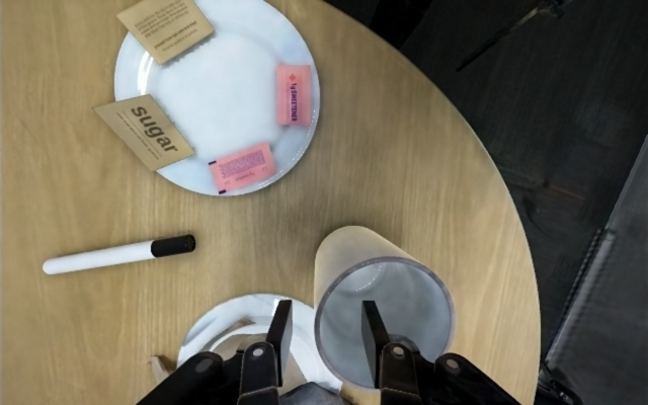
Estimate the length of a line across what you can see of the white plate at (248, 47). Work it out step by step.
True size ≈ 15.2 cm
Edges: (196, 42), (265, 186)
Size in the image = √((265 − 196)² + (186 − 42)²) = 160 px
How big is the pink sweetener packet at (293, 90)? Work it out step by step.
True size ≈ 5.6 cm
Edges: (293, 64), (293, 125)
Size in the image = 125 − 64 = 61 px
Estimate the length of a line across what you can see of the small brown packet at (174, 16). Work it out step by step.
True size ≈ 6.2 cm
Edges: (137, 41), (195, 2)
Size in the image = √((195 − 137)² + (41 − 2)²) = 70 px
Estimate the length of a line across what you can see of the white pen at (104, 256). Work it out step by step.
True size ≈ 10.4 cm
Edges: (42, 267), (150, 249)
Size in the image = √((150 − 42)² + (267 − 249)²) = 109 px
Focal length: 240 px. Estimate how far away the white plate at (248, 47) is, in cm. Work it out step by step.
Depth = focal length × true size ÷ size in the image = 240 × 15.2 ÷ 160 = 22.8 cm
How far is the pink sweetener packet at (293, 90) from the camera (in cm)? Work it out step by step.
Depth = focal length × true size ÷ size in the image = 240 × 5.6 ÷ 61 = 22.0 cm
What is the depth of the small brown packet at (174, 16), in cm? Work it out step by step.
Depth = focal length × true size ÷ size in the image = 240 × 6.2 ÷ 70 = 21.3 cm
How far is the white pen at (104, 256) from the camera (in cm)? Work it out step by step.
Depth = focal length × true size ÷ size in the image = 240 × 10.4 ÷ 109 = 22.9 cm
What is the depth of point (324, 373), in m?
0.278
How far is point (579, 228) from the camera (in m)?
1.082
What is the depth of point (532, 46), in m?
0.968
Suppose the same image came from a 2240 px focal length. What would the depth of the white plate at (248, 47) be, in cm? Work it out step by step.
Depth = focal length × true size ÷ size in the image = 2240 × 15.2 ÷ 160 = 212.8 cm
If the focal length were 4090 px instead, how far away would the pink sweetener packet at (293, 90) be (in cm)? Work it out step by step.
Depth = focal length × true size ÷ size in the image = 4090 × 5.6 ÷ 61 = 375.5 cm
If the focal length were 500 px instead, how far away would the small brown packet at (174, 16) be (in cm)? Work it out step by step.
Depth = focal length × true size ÷ size in the image = 500 × 6.2 ÷ 70 = 44.3 cm
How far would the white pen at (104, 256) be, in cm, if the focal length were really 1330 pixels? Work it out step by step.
Depth = focal length × true size ÷ size in the image = 1330 × 10.4 ÷ 109 = 126.9 cm
